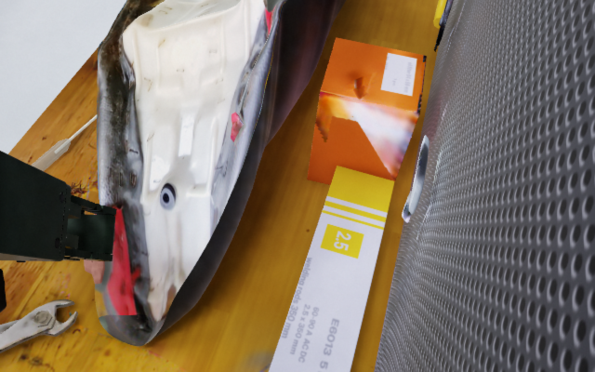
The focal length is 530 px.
### quick check: the orange cardboard box near (379, 136) or the white welding rod box near (334, 338) closer to cam? Answer in a sentence.
It looks like the white welding rod box is nearer.

### From where this photo was taken, how far away is the surface at (456, 142)? [inches] A rough figure will do. Answer in a sentence.
It's roughly 14 inches from the lens.

### Give the 3D distance separating the white welding rod box near (334, 338) and the silver pliers near (44, 313). [inches] A rough figure will do. Answer in a sentence.
It comes to 10 inches.

### depth of the surface at (568, 131)
[inches] A rough figure will do. Answer in a sentence.
The surface at (568, 131) sits about 6 inches away.

### From where this photo was taken, how far away is the silver pliers near (44, 313)? [inches] A rough figure will do. Tell me briefly.
About 18 inches from the camera.

### Please tell me the depth of the surface at (209, 60) as seen from the camera. [inches] A rough figure will do. Tell me briefly.
Approximately 18 inches.

### The surface at (401, 351) nearer to the lens than the surface at (442, 352)? Write 1 for yes and 0 for no.
0

### Order the surface at (429, 347) and the surface at (383, 73) by distance to the camera: which is closest? Answer in a sentence.
The nearer one is the surface at (429, 347).

